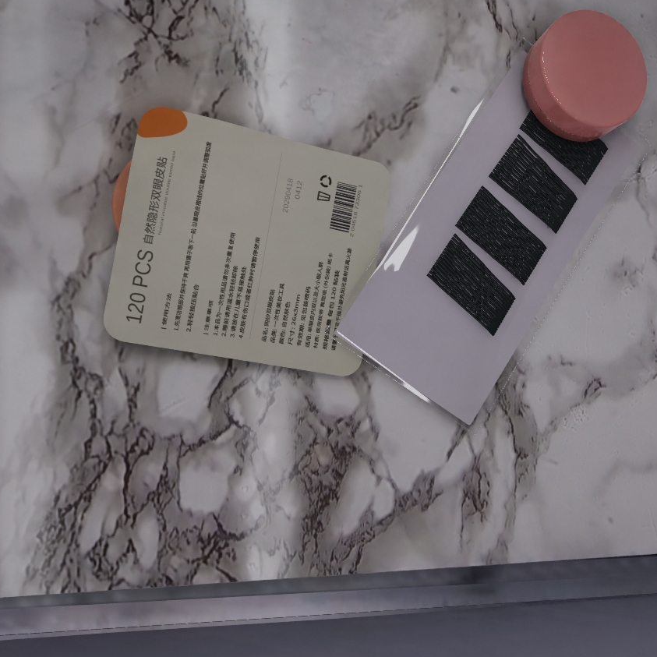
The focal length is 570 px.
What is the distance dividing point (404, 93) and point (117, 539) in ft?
0.775

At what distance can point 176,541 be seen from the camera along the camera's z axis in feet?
0.809

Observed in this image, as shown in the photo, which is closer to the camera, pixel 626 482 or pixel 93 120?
pixel 93 120

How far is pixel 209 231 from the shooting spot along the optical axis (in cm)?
24.3

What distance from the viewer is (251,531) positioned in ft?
0.824

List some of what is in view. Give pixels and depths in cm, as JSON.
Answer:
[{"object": "pink round compact", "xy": [582, 92], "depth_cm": 25.5}, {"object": "pale yellow packet", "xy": [267, 256], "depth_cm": 24.9}]

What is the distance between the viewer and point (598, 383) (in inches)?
10.85

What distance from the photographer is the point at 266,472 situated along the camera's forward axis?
9.94 inches

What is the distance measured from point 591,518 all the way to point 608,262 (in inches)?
5.04

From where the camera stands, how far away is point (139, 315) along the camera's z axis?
23.7 centimetres

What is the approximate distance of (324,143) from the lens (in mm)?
259

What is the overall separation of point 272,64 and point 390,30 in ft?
0.189

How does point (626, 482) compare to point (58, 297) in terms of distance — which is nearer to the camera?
point (58, 297)

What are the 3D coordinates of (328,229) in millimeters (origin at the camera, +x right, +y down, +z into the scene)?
(0, -44, 255)

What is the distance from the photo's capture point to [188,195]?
241mm

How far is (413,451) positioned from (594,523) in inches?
3.98

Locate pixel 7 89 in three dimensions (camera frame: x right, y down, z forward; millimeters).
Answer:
(-132, -98, 242)

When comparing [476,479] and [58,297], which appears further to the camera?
[476,479]
